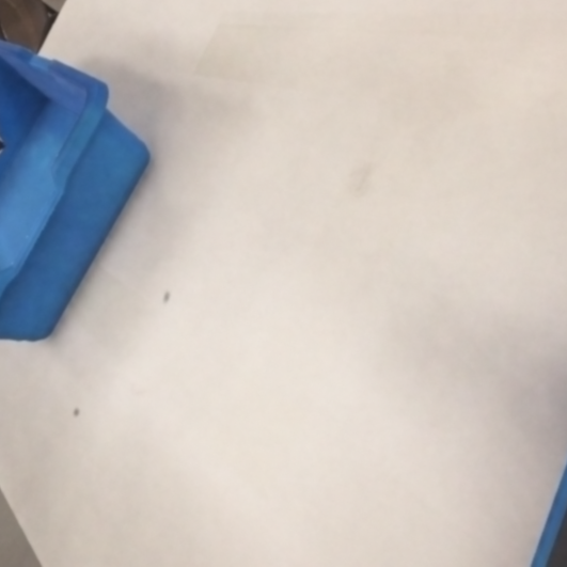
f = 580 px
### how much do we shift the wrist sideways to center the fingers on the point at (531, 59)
13.3cm to the right or so.

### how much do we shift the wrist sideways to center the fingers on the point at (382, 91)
6.8cm to the right or so.

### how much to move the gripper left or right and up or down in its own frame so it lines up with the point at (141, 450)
You'd move 8.4cm to the left and 21.0cm down.

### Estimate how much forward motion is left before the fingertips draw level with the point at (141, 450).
Approx. 19.8cm.

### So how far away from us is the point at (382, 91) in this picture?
It's about 34.8cm away.

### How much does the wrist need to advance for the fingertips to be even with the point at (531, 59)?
The point at (531, 59): 23.4cm.

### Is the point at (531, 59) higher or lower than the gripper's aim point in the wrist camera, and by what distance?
It's 2.7cm up.

